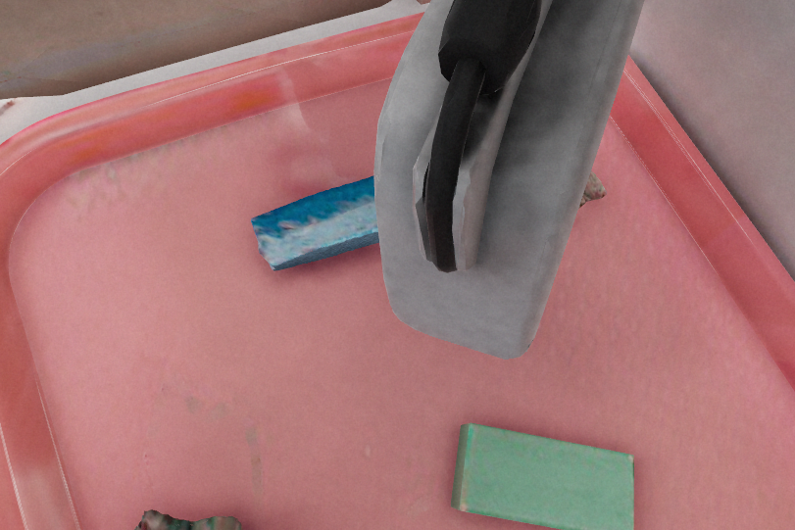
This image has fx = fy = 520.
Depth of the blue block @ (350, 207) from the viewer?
approximately 201 millimeters

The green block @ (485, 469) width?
approximately 29 millimeters

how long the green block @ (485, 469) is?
approximately 64 millimeters

